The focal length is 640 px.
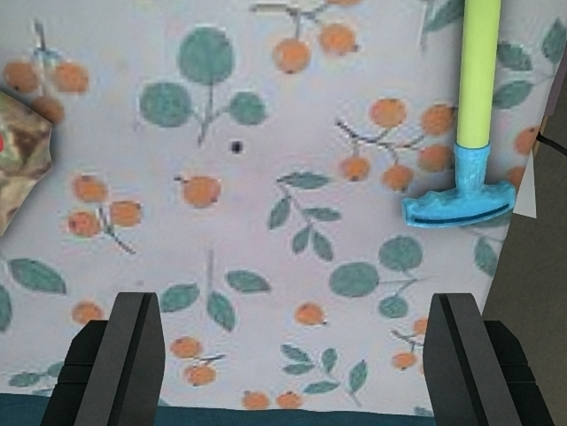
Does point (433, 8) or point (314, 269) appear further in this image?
point (314, 269)

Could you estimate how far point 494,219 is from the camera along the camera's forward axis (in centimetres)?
44.7

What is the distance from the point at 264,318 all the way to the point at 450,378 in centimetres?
38.0

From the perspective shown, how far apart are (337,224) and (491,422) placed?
34.9 cm

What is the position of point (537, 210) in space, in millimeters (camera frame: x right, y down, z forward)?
(504, -4, 1279)

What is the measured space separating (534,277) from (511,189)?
103.2cm

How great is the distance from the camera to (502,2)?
0.371 m

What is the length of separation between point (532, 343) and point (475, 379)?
4.858ft

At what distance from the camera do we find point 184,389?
20.63 inches

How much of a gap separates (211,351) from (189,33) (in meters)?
0.248

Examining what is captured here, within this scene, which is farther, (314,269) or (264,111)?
(314,269)

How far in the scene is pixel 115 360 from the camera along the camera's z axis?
10.8cm

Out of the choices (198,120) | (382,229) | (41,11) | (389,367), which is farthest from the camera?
(389,367)

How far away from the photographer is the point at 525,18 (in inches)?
14.80

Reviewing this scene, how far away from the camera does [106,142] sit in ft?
1.346

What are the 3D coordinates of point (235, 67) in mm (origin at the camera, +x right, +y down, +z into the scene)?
(-29, -87, 387)

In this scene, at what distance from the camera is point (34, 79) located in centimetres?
38.8

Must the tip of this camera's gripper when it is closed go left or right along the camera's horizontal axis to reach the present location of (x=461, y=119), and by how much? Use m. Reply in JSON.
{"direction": "right", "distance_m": 0.105}

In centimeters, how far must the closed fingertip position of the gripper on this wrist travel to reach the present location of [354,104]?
29.1

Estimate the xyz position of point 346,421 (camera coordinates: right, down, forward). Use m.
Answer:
(0.054, 0.177, 0.549)

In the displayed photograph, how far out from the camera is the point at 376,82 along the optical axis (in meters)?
0.394

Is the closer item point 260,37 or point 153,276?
point 260,37

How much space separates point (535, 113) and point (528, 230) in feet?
3.156

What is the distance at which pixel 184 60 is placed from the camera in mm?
384

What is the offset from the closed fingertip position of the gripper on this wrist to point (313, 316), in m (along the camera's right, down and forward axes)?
(0.020, 0.054, 0.360)

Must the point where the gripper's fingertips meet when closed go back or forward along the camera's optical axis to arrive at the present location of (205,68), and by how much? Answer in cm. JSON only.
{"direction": "forward", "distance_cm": 25.9}

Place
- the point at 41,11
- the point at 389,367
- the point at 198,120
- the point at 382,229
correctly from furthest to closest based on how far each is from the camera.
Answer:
the point at 389,367 → the point at 382,229 → the point at 198,120 → the point at 41,11
